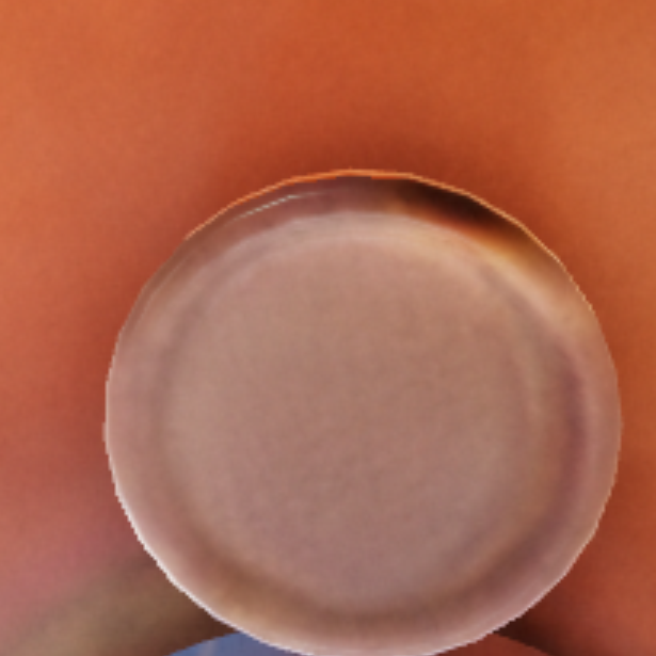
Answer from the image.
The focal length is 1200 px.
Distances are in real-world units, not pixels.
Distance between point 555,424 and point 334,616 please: Measured in 3D, the distance from point 555,424 to point 334,616 is 0.025 meters.
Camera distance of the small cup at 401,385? The image puts the small cup at 401,385 at a depth of 0.094 meters.
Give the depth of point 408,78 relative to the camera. The distance from the camera to point 408,78 is 0.112 meters.
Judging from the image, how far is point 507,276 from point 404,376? The distance of point 507,276 from point 404,376 is about 0.011 meters.
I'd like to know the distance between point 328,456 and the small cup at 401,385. The distance separating point 328,456 and the small cup at 401,385 is roughly 0.008 meters.
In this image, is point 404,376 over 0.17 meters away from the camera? No
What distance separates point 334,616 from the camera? The distance between the lens and point 334,616 is 0.100 meters.
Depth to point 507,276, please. The camera is separated from point 507,276 by 0.090 meters.
